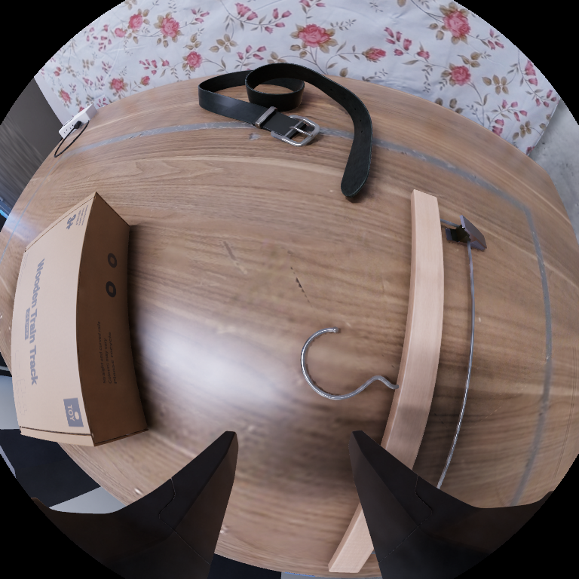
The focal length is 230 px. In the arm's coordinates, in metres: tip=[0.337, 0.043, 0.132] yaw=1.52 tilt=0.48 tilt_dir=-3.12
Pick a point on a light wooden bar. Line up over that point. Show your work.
Light wooden bar: at (413, 415)
Spot straight below the gripper: (295, 410)
Error right in the picture ≈ 0.082 m
Error up in the picture ≈ -0.009 m
Picture right, in the arm's axes = (cos(yaw), sin(yaw)) = (cos(1.52), sin(1.52)) = (0.051, 0.999)
Picture up, in the arm's axes = (-sin(yaw), cos(yaw)) = (-0.999, 0.051)
Move = error right × picture right + error up × picture up = 0.082 × (0.051, 0.999) + (-0.009) × (-0.999, 0.051) = (0.013, 0.081) m
New position = tip + move = (0.337, 0.043) + (0.013, 0.081) = (0.350, 0.124) m
Distance to move = √(0.013² + 0.081²) = 0.082 m
Lined up to begin with (within 0.02 m)? 0.082 ≥ 0.02, so no
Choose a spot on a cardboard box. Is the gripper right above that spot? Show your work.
Cardboard box: at (69, 303)
Spot straight below the gripper: (295, 410)
Error right in the picture ≈ -0.156 m
Error up in the picture ≈ 0.059 m
Picture right, in the arm's axes = (cos(yaw), sin(yaw)) = (cos(1.52), sin(1.52)) = (0.051, 0.999)
Picture up, in the arm's axes = (-sin(yaw), cos(yaw)) = (-0.999, 0.051)
Move = error right × picture right + error up × picture up = -0.156 × (0.051, 0.999) + 0.059 × (-0.999, 0.051) = (-0.067, -0.153) m
New position = tip + move = (0.337, 0.043) + (-0.067, -0.153) = (0.270, -0.110) m
Distance to move = √((-0.067)² + (-0.153)²) = 0.167 m
Lined up (within 0.02 m)? 0.167 ≥ 0.02, so no
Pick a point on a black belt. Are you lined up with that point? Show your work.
Black belt: at (262, 106)
Spot straight below the gripper: (295, 410)
Error right in the picture ≈ -0.039 m
Error up in the picture ≈ 0.346 m
Picture right, in the arm's axes = (cos(yaw), sin(yaw)) = (cos(1.52), sin(1.52)) = (0.051, 0.999)
Picture up, in the arm's axes = (-sin(yaw), cos(yaw)) = (-0.999, 0.051)
Move = error right × picture right + error up × picture up = -0.039 × (0.051, 0.999) + 0.346 × (-0.999, 0.051) = (-0.348, -0.021) m
New position = tip + move = (0.337, 0.043) + (-0.348, -0.021) = (-0.011, 0.022) m
Distance to move = √((-0.348)² + (-0.021)²) = 0.349 m
Lined up (within 0.02 m)? 0.349 ≥ 0.02, so no
